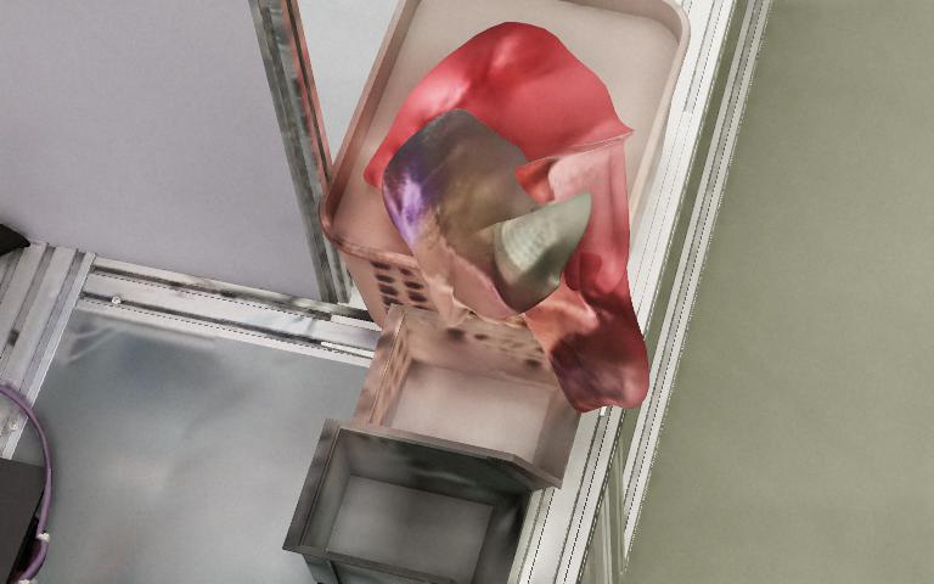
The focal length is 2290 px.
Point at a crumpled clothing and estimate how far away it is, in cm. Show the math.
Pixel: (510, 239)
Endpoints: (429, 291), (522, 151)
Size in the image = √((522 − 429)² + (291 − 151)²) = 168 px
Actual size ≈ 14.2 cm
Depth = focal length × actual size / size in the image = 2290 × 14.2 / 168 = 193.6 cm
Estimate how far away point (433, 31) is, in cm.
209.4
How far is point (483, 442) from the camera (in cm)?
202.8
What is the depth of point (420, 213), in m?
1.94
